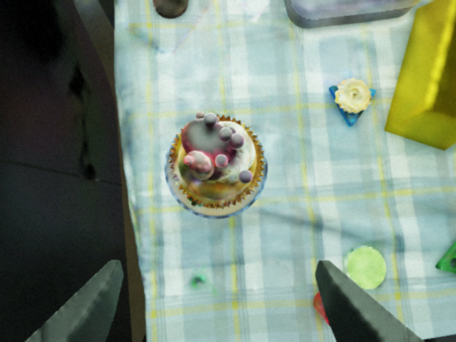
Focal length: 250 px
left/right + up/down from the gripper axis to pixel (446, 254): 25.8 centimeters to the right, 12.1 centimeters down.
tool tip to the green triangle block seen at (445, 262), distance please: 30.4 centimeters.
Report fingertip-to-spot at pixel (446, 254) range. 31.1 centimeters.
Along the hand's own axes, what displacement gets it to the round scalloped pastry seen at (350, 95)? 15.7 centimeters to the right, 3.2 centimeters up, 21.6 centimeters forward.
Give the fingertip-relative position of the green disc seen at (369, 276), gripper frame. 17.0 centimeters to the right, 13.9 centimeters down, 10.9 centimeters forward.
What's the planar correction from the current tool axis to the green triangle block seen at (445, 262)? 25.2 centimeters to the right, 12.5 centimeters down.
